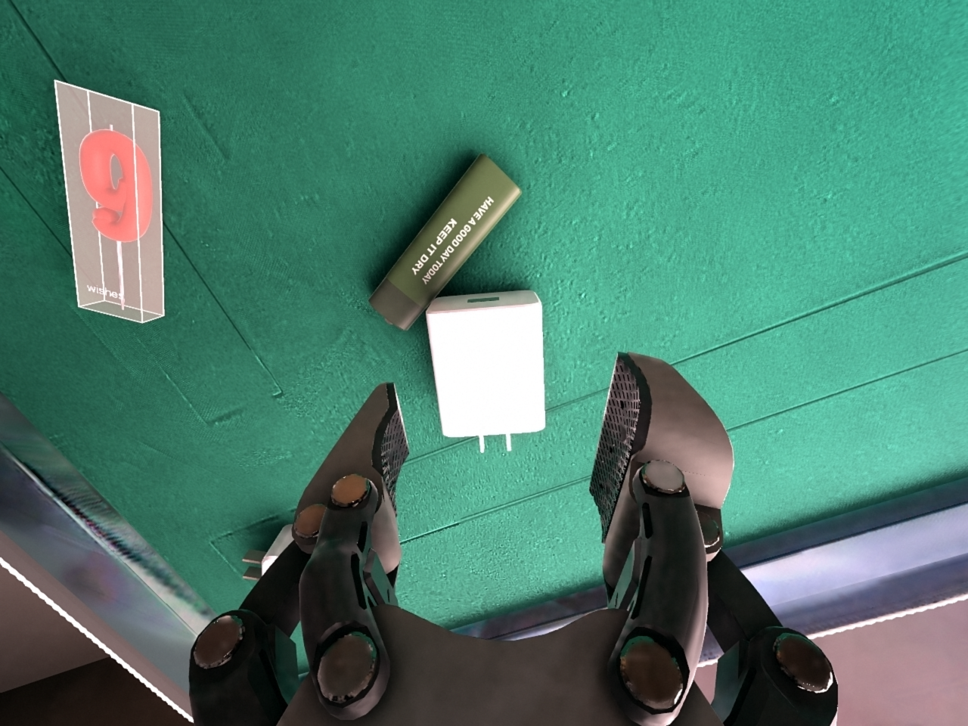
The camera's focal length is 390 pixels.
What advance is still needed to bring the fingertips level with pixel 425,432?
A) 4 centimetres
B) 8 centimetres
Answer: A
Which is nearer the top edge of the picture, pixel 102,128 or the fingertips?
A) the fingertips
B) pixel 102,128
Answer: B
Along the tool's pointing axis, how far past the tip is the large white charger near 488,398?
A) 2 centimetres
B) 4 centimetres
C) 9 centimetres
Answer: A
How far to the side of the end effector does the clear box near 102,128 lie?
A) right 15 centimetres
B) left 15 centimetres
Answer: B
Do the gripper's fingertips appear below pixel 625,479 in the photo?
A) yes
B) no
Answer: B
